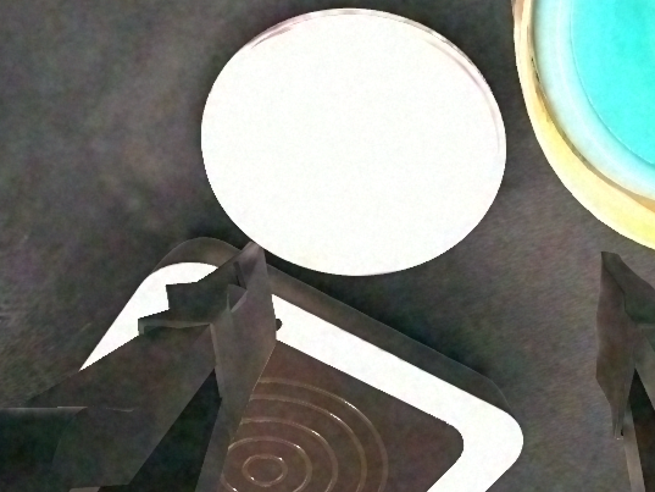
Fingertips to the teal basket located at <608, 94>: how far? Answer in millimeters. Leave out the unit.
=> 57
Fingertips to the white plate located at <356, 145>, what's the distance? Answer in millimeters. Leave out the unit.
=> 161
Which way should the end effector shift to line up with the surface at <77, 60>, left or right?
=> left
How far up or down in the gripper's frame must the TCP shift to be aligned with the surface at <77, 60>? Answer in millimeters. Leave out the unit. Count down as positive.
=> 12
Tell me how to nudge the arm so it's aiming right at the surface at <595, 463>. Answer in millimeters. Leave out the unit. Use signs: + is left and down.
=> (-57, 204)
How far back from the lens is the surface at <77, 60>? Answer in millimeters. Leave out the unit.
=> 325
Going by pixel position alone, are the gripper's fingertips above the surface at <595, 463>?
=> yes
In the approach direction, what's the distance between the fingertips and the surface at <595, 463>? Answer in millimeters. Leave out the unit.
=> 176
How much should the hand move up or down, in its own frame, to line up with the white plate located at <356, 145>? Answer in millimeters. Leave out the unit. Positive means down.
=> 44
